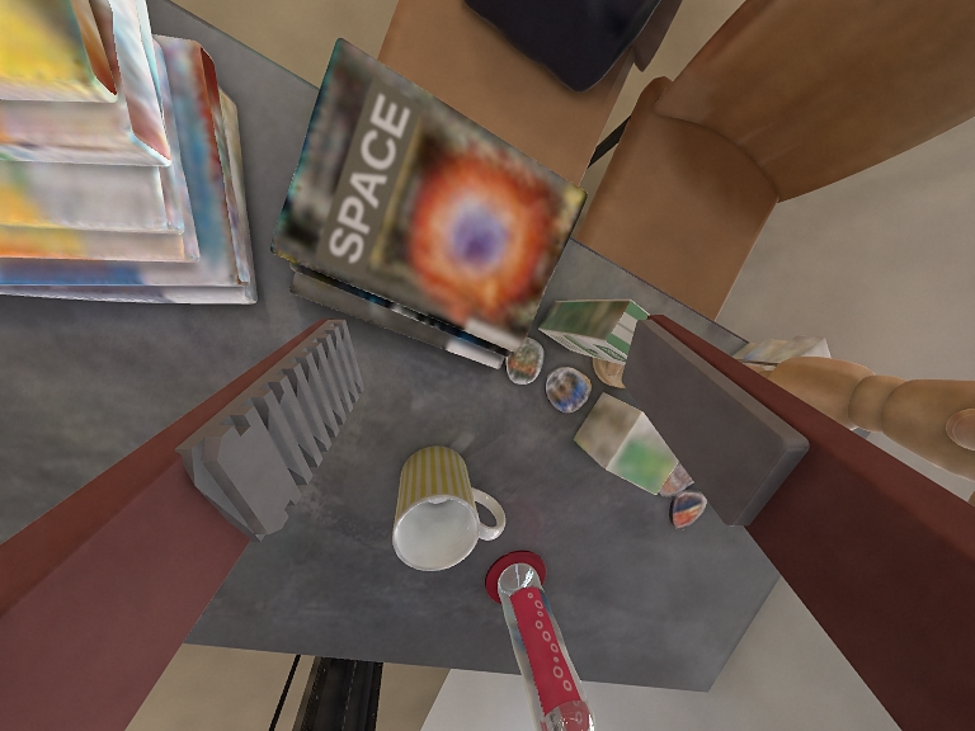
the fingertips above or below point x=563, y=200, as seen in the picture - below
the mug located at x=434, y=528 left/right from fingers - 5.7 centimetres left
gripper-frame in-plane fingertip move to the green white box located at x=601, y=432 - 13.6 centimetres right and 21.1 centimetres down
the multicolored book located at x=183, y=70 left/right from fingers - 21.6 centimetres left
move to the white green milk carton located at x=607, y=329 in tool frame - 9.3 centimetres right, 5.6 centimetres down and 13.9 centimetres forward
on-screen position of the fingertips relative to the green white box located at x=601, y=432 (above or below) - above
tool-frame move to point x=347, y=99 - 10.5 centimetres left, 9.5 centimetres up and 23.2 centimetres forward
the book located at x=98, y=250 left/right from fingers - 27.3 centimetres left
